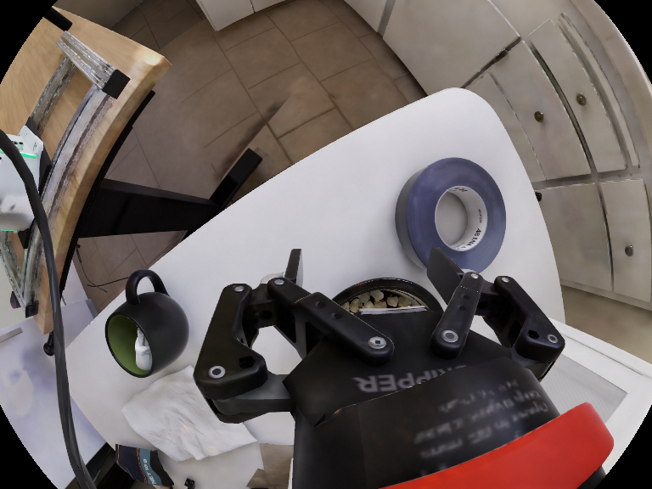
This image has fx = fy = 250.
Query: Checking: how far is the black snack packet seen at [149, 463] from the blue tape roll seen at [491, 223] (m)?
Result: It comes to 0.826 m.
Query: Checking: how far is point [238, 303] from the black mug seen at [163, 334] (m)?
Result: It comes to 0.226 m.
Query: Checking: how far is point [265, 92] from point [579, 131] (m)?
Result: It comes to 1.240 m.
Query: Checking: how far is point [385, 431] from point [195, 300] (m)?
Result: It comes to 0.357 m.
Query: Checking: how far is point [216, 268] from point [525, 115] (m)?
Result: It comes to 0.927 m.
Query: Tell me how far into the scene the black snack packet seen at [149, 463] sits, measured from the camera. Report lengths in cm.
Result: 31.3 cm or so.
